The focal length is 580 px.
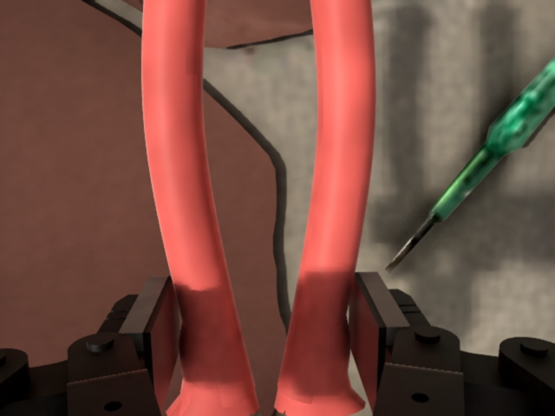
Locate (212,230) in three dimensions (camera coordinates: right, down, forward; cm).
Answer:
(-1.6, 0.6, 14.2)

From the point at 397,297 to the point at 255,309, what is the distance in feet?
0.393

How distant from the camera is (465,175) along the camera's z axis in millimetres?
249

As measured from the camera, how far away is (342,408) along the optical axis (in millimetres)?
152

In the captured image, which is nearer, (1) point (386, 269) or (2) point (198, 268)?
(2) point (198, 268)

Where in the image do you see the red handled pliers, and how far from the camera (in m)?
(204, 370), 0.146 m

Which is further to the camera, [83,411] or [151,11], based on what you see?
[151,11]

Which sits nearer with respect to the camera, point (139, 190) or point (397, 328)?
point (397, 328)

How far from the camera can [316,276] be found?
0.144 metres

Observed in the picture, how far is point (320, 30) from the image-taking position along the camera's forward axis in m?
0.134

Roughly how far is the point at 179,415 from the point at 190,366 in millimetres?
15

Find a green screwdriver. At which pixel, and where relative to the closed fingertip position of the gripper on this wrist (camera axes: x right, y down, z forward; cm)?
(518, 112), offset (10.4, -6.8, 9.0)

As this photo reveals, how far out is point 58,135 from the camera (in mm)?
222

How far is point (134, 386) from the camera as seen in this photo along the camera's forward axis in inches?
3.42

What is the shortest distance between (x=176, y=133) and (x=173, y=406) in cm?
7.3

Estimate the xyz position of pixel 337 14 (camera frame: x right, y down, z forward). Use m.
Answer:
(0.014, -0.044, 0.131)

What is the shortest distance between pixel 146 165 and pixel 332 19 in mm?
120

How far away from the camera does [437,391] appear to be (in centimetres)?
8.5

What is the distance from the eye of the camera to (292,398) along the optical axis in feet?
0.492
